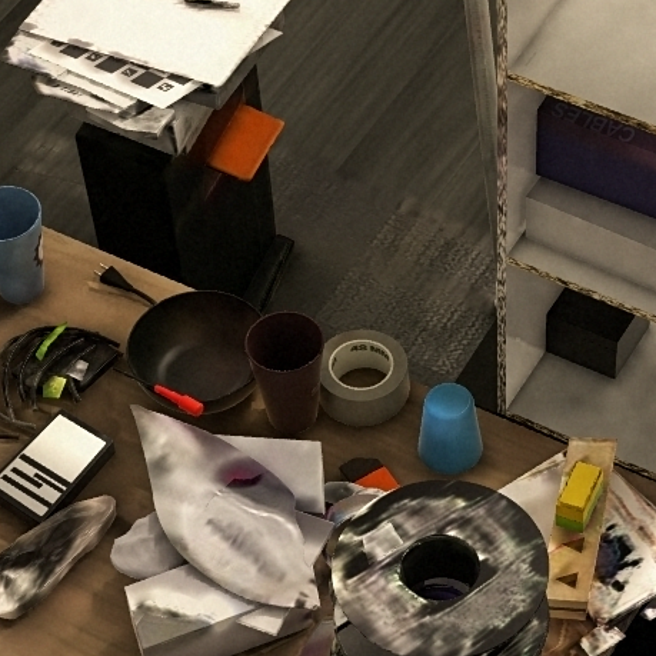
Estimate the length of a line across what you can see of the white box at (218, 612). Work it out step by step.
True size ≈ 9.5 cm
Opposite edges: (204, 574), (233, 654)
Size in the image = √((233 - 204)² + (654 - 574)²) = 85 px
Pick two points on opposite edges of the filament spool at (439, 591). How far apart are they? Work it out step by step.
True size ≈ 19.1 cm
Opposite edges: (334, 591), (545, 591)
Size in the image = 545 - 334 = 211 px
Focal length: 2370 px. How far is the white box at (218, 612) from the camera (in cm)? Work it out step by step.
Distance = focal length · true size / size in the image = 2370 · 9.5 / 85 = 264.9 cm
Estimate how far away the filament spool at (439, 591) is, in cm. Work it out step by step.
Distance = focal length · true size / size in the image = 2370 · 19.1 / 211 = 214.5 cm
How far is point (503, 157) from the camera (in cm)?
267.7
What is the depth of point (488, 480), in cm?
272.0
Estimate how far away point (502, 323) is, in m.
2.916
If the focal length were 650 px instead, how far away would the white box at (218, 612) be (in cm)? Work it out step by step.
Distance = focal length · true size / size in the image = 650 · 9.5 / 85 = 72.6 cm
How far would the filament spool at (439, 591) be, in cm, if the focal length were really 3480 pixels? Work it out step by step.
Distance = focal length · true size / size in the image = 3480 · 19.1 / 211 = 315.0 cm
